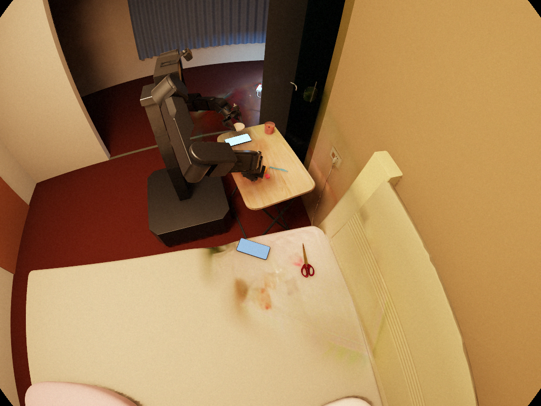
depth reading for the phone at (252, 247):
1.104 m.
the surface at (171, 377) observed depth:
0.726 m.
nearer to lens (the surface at (362, 153) / the surface at (374, 178)):
The surface at (374, 178).
distance camera to the surface at (214, 389):
0.722 m.
the phone at (252, 247) ↔ the surface at (171, 377) distance:
0.756 m.
more distant: the surface at (312, 51) or the surface at (288, 317):
The surface at (312, 51).
the surface at (294, 209) camera range:
1.912 m.
